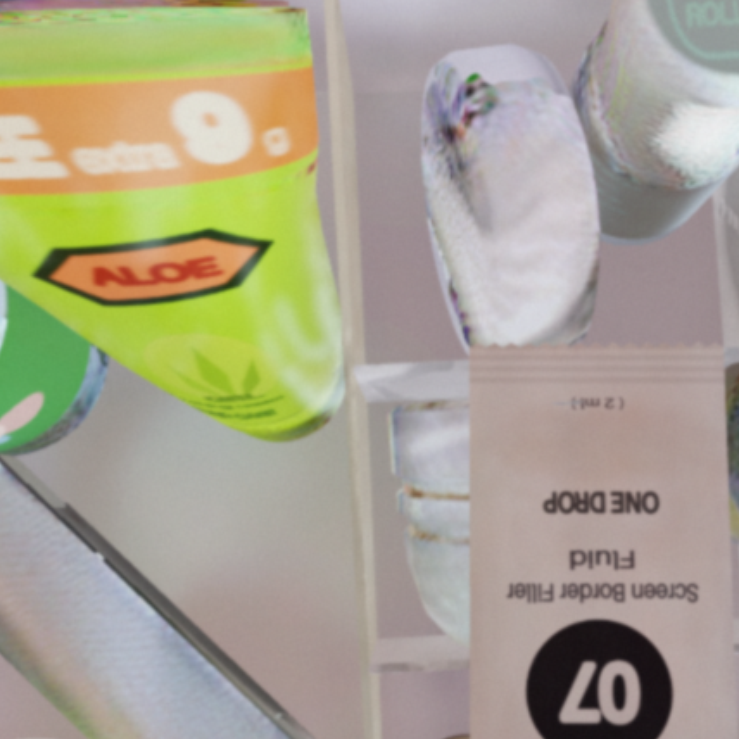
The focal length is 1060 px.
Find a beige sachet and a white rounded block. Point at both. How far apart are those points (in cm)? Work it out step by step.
Beige sachet: at (632, 487), depth ~ 15.8 cm
White rounded block: at (486, 144), depth ~ 16.7 cm
Difference in the image plane ~ 5.8 cm
Depth difference = 16.7 - 15.8 = 0.9 cm
Distance = sqrt(difference in the image plane**2 + depth difference**2) = sqrt(5.8**2 + 0.9**2) = 5.9 cm
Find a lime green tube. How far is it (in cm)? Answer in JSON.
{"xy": [190, 130], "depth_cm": 8.1}
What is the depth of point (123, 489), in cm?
21.5
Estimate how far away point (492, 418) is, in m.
0.161
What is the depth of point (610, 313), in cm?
22.1
